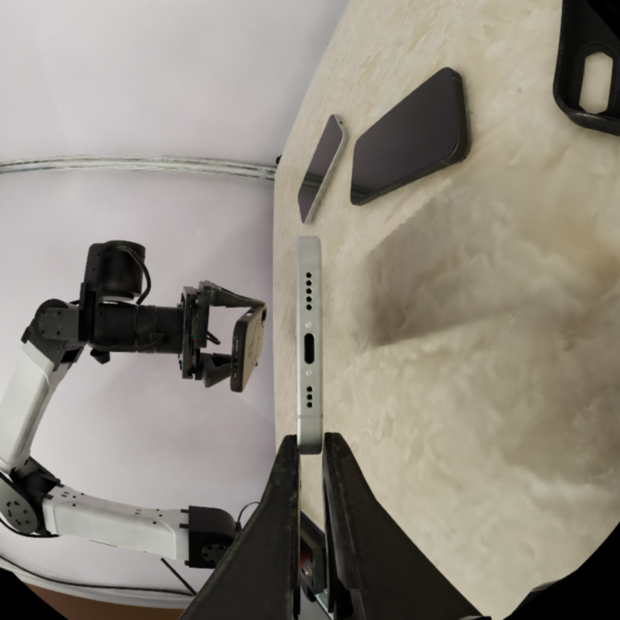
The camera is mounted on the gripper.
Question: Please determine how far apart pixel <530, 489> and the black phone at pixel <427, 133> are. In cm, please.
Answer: 20 cm.

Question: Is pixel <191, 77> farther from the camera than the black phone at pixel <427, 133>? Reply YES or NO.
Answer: YES.

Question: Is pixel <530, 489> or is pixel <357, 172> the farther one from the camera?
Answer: Pixel <357, 172>.

